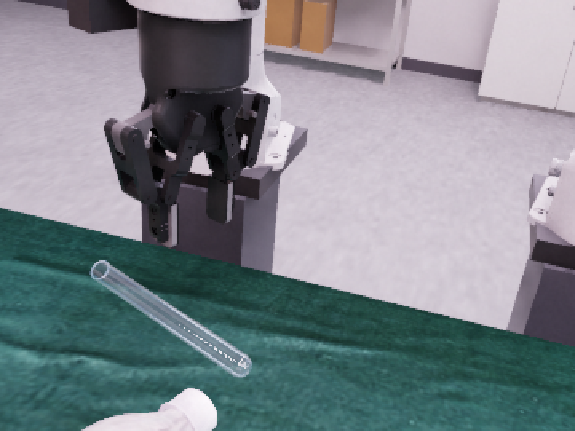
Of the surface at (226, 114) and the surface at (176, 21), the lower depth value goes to the surface at (176, 21).
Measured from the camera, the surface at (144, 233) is 86.5 cm away.
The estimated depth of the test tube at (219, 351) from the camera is 51.3 cm.
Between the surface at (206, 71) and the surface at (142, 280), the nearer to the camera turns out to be the surface at (206, 71).
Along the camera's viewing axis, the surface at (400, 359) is 54.6 cm out.
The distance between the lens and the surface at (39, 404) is 47.6 cm.
